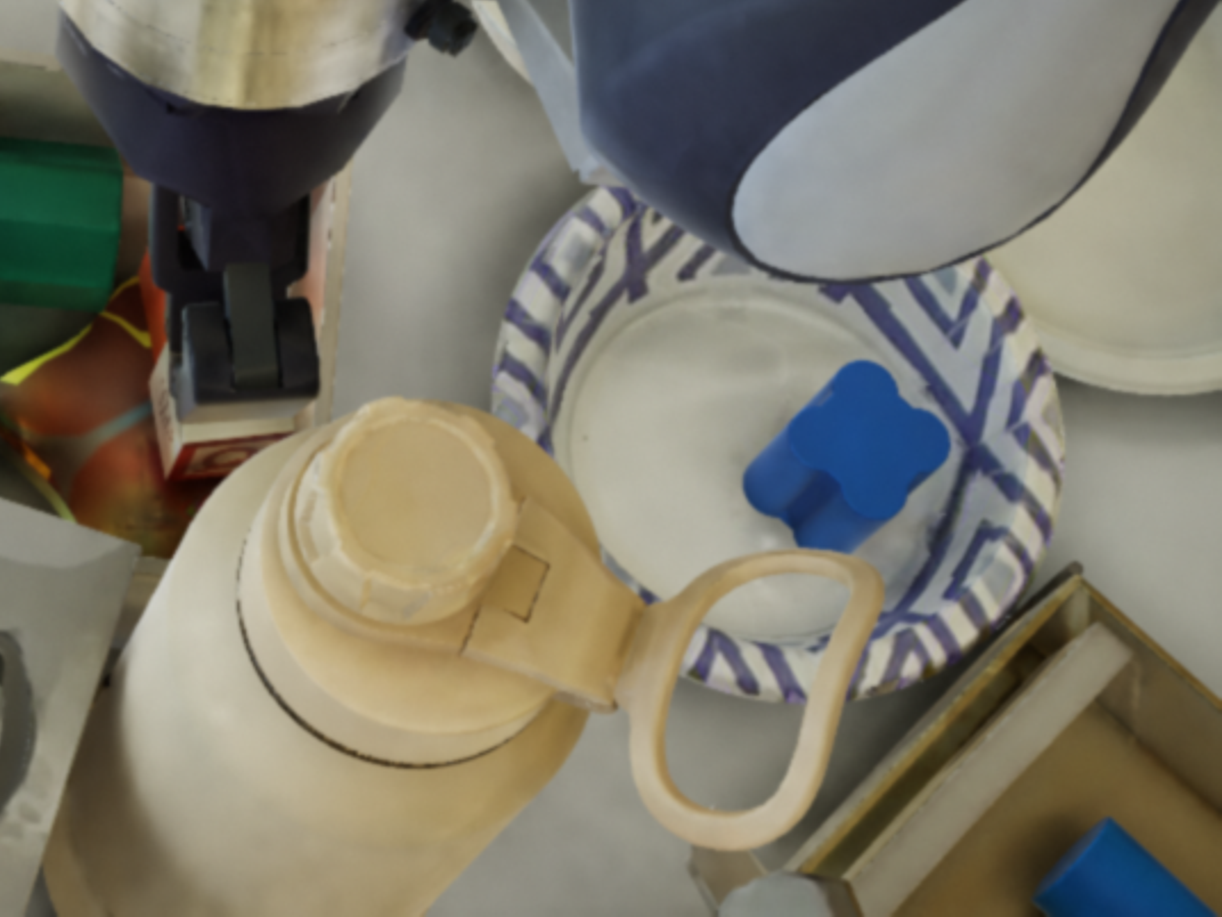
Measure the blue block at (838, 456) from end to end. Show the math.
Real size ≈ 3.5 cm
Opposite edges: (795, 415), (898, 513)
Size in pixels = √((898 - 795)² + (513 - 415)²) = 142 px
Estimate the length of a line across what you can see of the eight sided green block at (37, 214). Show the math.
Real size ≈ 4.1 cm
Opposite edges: (30, 305), (44, 141)
Size in pixels = √((44 - 30)² + (305 - 141)²) = 165 px
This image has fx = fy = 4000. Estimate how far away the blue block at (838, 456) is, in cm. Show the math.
Distance = focal length × real size / size in pixels = 4000 × 3.5 / 142 = 98.6 cm
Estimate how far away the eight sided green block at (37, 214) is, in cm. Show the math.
Distance = focal length × real size / size in pixels = 4000 × 4.1 / 165 = 99.4 cm
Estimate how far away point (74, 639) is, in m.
0.86
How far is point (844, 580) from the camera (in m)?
0.77
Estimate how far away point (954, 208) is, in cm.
66.7
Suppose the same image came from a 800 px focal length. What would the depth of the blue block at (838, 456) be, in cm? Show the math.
Distance = focal length × real size / size in pixels = 800 × 3.5 / 142 = 19.7 cm
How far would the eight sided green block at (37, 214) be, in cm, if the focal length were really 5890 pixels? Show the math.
Distance = focal length × real size / size in pixels = 5890 × 4.1 / 165 = 146.4 cm
